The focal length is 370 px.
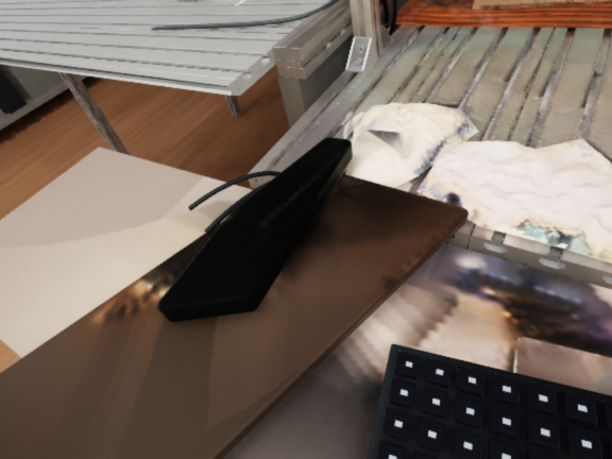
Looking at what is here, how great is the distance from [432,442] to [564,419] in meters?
0.074

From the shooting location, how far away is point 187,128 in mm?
2024

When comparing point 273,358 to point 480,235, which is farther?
point 480,235

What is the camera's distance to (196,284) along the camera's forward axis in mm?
281

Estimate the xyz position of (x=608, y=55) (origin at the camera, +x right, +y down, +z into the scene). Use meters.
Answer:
(0.355, -0.204, 0.444)

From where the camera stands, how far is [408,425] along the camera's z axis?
21.5cm

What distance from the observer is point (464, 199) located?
32.8 cm

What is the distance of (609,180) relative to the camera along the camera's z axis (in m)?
0.315

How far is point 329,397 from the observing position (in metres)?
0.257

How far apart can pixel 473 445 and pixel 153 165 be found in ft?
1.512

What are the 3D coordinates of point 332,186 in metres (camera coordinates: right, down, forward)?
(0.024, -0.040, 0.351)

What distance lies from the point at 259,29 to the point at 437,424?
0.512 m

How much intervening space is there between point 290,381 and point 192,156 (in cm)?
173.5

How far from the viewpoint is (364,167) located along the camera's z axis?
1.199 ft

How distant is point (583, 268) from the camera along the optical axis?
10.81 inches

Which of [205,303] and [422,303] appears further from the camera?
[422,303]

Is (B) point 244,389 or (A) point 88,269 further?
(A) point 88,269
